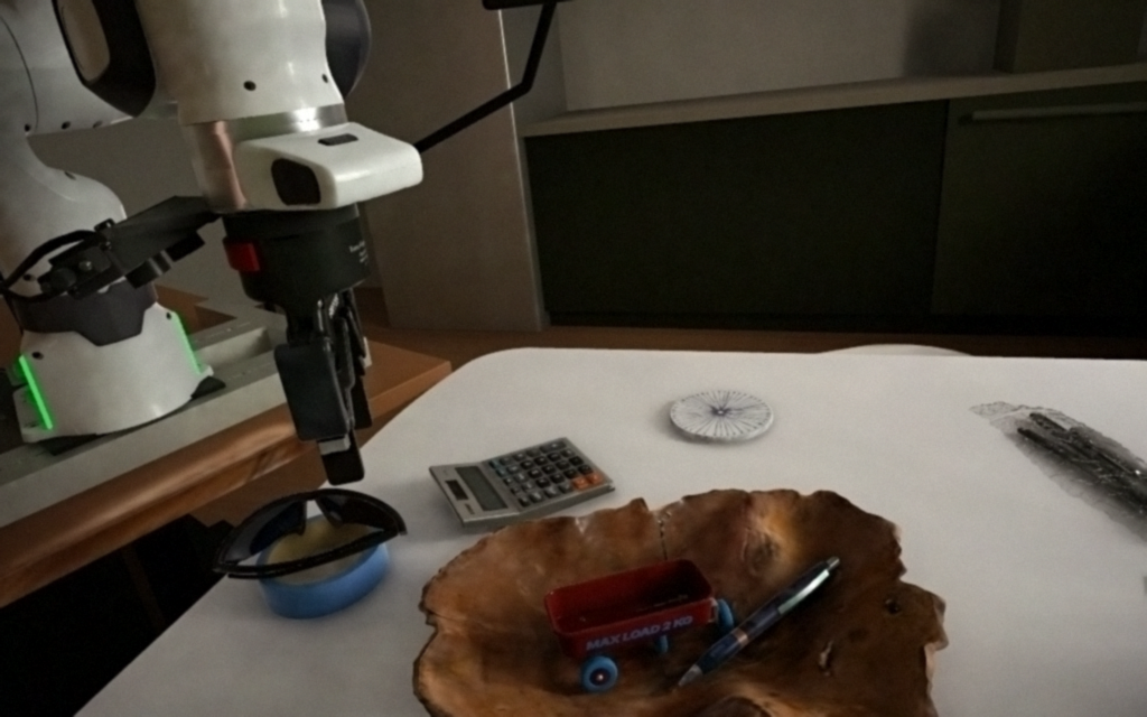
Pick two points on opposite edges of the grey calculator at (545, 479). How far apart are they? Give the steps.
Physical size ~ 13.9 cm
Edges: (447, 501), (599, 467)
Size in the image = sqrt((599 - 447)**2 + (501 - 467)**2) = 156 px
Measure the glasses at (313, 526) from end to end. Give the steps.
Physical size ~ 12.7 cm
Edges: (216, 555), (389, 505)
Size in the image = sqrt((389 - 216)**2 + (555 - 505)**2) = 180 px
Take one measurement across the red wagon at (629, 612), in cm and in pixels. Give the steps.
Physical size ~ 10.0 cm
Edges: (562, 654), (699, 569)
Size in the image = sqrt((699 - 562)**2 + (654 - 569)**2) = 161 px
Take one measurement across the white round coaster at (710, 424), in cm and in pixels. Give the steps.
Physical size ~ 10.1 cm
Edges: (669, 416), (772, 416)
Size in the image = 772 - 669 = 103 px
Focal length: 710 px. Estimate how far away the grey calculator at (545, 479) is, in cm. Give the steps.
Depth = focal length * physical size / size in the image = 710 * 13.9 / 156 = 63.3 cm
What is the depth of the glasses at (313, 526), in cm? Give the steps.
Depth = focal length * physical size / size in the image = 710 * 12.7 / 180 = 50.1 cm
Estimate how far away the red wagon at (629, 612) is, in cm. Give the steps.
Depth = focal length * physical size / size in the image = 710 * 10.0 / 161 = 44.1 cm
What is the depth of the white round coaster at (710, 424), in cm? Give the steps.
Depth = focal length * physical size / size in the image = 710 * 10.1 / 103 = 69.6 cm
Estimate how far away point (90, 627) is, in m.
1.27
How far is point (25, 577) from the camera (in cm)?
57.9
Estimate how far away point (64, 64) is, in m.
0.62
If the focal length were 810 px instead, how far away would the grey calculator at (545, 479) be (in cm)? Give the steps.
Depth = focal length * physical size / size in the image = 810 * 13.9 / 156 = 72.2 cm
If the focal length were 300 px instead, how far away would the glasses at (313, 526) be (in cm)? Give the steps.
Depth = focal length * physical size / size in the image = 300 * 12.7 / 180 = 21.2 cm
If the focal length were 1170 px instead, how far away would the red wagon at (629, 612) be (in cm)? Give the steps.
Depth = focal length * physical size / size in the image = 1170 * 10.0 / 161 = 72.7 cm
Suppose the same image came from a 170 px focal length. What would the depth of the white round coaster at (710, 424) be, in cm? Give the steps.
Depth = focal length * physical size / size in the image = 170 * 10.1 / 103 = 16.7 cm
